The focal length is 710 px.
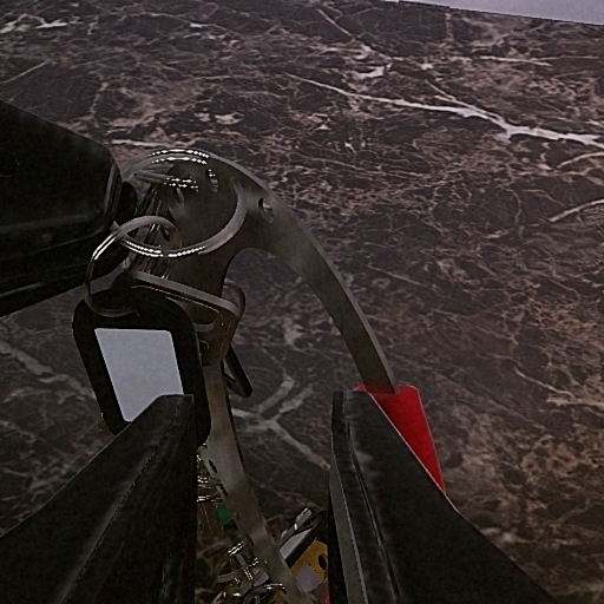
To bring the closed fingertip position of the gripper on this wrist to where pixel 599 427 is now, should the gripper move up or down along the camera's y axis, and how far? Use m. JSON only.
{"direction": "down", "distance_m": 0.035}

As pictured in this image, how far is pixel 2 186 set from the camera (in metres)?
0.104

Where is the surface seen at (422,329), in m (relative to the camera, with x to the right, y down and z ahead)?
(0.055, 0.013, 0.327)

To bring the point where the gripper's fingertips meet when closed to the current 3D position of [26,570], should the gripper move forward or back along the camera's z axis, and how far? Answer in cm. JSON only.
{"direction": "back", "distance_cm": 4.4}

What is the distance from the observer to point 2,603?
0.164 feet

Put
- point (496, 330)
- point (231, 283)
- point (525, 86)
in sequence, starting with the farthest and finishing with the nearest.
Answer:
point (525, 86) > point (496, 330) > point (231, 283)

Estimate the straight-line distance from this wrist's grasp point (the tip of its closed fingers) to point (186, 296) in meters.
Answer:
0.031

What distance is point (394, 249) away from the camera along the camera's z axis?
1.182 ft

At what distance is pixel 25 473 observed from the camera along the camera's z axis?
0.888ft

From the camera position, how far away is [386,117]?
434mm

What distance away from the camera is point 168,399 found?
9.2 cm

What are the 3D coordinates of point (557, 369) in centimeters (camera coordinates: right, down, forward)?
(11.3, 3.0, 31.6)

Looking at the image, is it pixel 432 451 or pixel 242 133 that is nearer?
pixel 432 451

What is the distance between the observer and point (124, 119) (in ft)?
1.374

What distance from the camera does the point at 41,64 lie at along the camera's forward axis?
0.452 m

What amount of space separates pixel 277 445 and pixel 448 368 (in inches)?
3.32

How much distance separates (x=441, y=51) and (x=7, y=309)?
438mm

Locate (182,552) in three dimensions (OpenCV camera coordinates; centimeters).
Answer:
(-1.4, 3.0, 8.6)

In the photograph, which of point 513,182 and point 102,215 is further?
point 513,182

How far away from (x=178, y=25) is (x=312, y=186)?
0.188 m

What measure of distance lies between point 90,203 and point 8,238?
0.49 inches

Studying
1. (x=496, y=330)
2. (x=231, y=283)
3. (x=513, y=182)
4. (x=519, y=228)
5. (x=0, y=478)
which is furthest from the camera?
(x=513, y=182)

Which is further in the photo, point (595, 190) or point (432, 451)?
point (595, 190)

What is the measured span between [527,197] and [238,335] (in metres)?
0.184

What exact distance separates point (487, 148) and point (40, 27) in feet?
1.005

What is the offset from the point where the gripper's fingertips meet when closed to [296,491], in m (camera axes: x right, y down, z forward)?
(0.003, 0.054, 0.173)

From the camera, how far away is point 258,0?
0.521m
